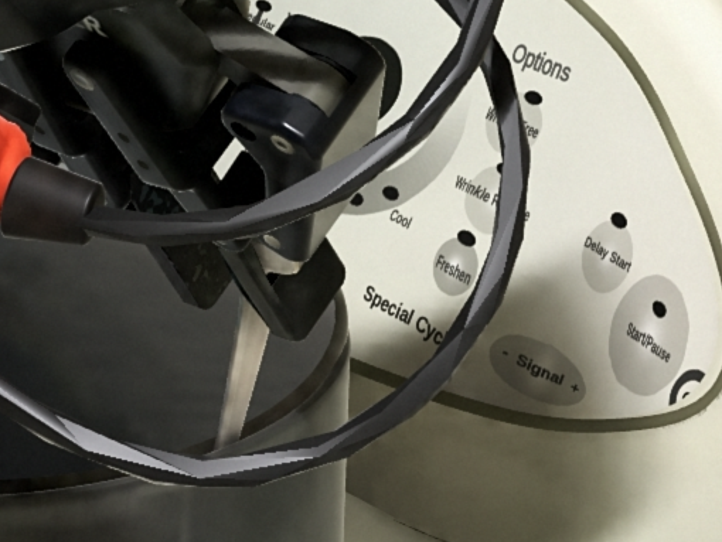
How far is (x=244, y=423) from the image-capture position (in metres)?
0.92

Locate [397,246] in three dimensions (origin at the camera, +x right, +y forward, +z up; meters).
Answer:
(0.011, 1.177, 0.007)

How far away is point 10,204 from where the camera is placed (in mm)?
699

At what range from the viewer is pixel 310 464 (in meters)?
0.68

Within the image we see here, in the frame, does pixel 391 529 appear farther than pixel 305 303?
Yes

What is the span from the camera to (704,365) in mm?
1085

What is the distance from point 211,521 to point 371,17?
1.084 feet

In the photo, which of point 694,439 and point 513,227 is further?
point 694,439

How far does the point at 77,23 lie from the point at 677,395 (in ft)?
1.13

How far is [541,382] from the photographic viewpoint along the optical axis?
1.13m

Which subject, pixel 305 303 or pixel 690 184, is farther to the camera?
pixel 690 184

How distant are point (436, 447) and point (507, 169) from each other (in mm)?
458

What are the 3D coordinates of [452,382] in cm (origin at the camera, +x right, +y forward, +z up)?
(2.6, 114.9, -3.2)

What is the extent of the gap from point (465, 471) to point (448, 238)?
7.1 centimetres

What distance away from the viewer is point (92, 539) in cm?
89.4

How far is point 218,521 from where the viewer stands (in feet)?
2.99

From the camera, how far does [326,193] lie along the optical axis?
2.229ft

